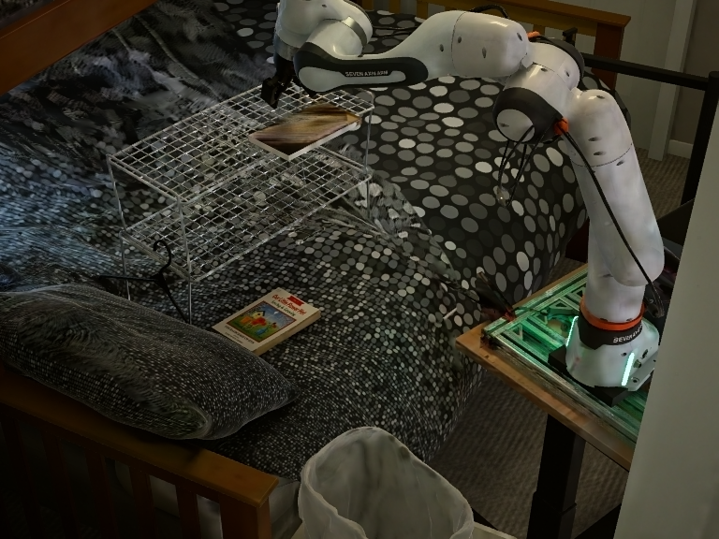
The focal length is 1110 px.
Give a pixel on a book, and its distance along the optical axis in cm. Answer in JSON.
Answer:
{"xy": [260, 335], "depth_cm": 231.0}

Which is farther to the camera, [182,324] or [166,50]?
[166,50]

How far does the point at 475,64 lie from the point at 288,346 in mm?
752

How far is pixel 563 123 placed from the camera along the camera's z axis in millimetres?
1844

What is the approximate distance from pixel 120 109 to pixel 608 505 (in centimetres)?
172.8

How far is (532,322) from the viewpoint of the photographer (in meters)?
2.389

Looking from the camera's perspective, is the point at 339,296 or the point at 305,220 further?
the point at 305,220

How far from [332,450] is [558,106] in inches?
26.87

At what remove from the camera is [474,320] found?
2589 millimetres

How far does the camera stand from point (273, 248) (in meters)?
2.568

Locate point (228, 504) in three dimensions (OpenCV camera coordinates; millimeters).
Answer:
(-216, 390, 1835)

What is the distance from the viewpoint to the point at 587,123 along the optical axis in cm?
185.8

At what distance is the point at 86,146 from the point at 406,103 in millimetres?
902

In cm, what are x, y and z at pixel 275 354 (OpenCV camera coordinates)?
(-17.3, 17.5, 228.9)

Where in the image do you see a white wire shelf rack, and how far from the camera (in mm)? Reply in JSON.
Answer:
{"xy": [150, 254], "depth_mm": 2312}

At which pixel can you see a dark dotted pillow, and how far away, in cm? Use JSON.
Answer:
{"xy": [80, 321], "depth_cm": 197.7}

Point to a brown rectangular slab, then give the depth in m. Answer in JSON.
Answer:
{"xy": [336, 122], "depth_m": 2.356}

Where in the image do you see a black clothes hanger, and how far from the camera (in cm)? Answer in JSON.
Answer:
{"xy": [159, 276], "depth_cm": 228.8}

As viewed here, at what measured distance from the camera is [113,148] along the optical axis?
9.726ft

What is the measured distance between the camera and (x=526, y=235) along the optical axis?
2840mm

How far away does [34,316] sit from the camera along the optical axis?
1.985 m

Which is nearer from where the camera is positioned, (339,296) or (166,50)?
(339,296)
